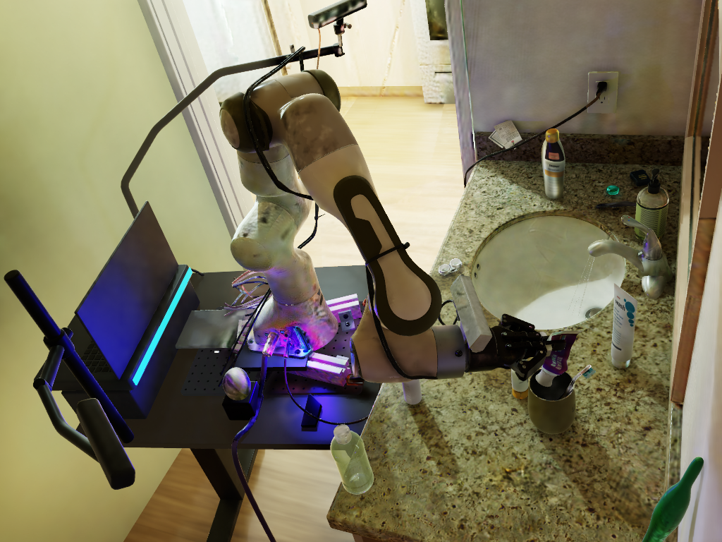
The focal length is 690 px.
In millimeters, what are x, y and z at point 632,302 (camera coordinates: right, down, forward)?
(490, 57, 1237)

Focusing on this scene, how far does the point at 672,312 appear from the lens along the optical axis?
4.730ft

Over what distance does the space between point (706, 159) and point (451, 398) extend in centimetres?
64.2

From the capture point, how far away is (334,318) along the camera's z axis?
1667 millimetres

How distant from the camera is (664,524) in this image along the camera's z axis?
0.847 m

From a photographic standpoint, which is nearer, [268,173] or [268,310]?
[268,173]

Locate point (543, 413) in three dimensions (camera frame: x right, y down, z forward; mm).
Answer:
(326, 253, 1224)

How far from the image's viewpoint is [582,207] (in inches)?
69.36

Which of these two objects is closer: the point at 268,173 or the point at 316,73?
the point at 268,173

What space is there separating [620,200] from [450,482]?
0.913 m

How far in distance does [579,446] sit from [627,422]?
0.341 ft

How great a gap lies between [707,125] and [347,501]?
3.109 ft

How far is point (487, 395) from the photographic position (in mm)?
1369

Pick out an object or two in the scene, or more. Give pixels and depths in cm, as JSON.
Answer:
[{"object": "computer equipment", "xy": [104, 334], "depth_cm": 150.9}, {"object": "toothpaste tube", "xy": [557, 365], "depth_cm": 119.7}, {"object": "soap dispenser", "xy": [657, 198], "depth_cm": 153.7}, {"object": "green handled pole", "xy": [664, 526], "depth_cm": 85.0}, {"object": "white tube", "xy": [621, 318], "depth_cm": 128.3}, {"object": "clear plastic bottle", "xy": [350, 468], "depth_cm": 119.7}]

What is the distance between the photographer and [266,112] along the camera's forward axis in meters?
1.123

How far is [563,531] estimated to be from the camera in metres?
1.133

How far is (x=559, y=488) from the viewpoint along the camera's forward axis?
46.87 inches

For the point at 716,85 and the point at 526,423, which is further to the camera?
the point at 526,423
